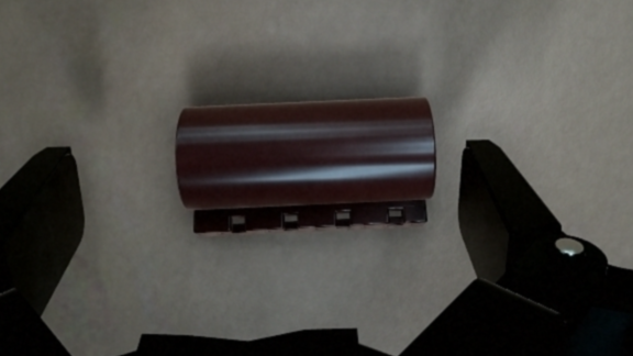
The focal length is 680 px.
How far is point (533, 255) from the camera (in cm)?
11.1
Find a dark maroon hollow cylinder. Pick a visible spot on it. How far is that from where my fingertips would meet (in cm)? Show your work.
Where the fingertips would meet: pixel (274, 158), depth: about 16.9 cm
Dark maroon hollow cylinder: pixel (265, 141), depth: about 15.9 cm
Ahead = object depth - fingertip depth = 15.9 - 16.9 = -1.0 cm
Right of the fingertips: about -0.1 cm
Down from the fingertips: about -0.5 cm
Distance = sqrt(ahead^2 + right^2 + down^2) = sqrt((-1.0)^2 + (-0.1)^2 + (-0.5)^2) = 1.1 cm
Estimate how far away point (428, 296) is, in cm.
20.5
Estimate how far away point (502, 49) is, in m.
0.179
